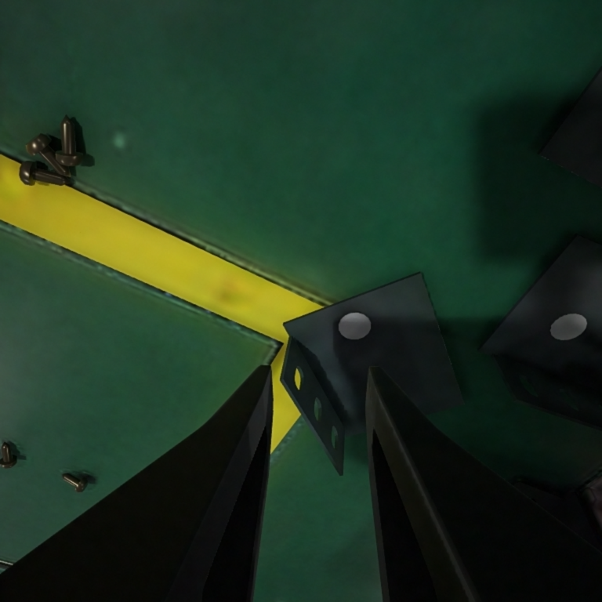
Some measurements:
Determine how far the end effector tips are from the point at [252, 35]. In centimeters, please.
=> 8.6
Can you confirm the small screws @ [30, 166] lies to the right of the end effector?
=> No
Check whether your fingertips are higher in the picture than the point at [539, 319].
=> No
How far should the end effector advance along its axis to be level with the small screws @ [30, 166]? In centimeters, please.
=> 3.9
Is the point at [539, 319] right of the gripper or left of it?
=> right
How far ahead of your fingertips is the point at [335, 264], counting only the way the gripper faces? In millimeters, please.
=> 44
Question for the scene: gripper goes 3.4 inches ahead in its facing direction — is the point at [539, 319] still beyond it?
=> No
